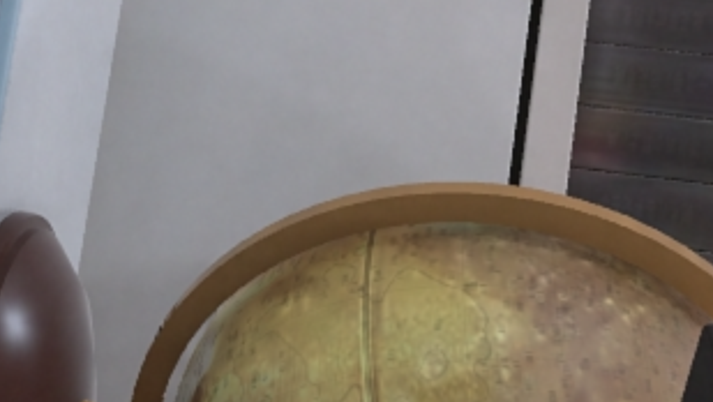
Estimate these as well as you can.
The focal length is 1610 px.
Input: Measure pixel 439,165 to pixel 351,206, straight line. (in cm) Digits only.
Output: 18
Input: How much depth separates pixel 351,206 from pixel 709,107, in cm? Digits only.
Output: 19
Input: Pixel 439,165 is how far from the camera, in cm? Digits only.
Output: 68
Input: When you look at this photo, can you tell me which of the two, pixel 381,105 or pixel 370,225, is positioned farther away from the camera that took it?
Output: pixel 381,105
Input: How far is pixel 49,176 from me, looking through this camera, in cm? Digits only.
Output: 60
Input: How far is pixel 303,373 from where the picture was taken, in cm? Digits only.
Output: 48
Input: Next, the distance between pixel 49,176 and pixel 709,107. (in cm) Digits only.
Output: 28
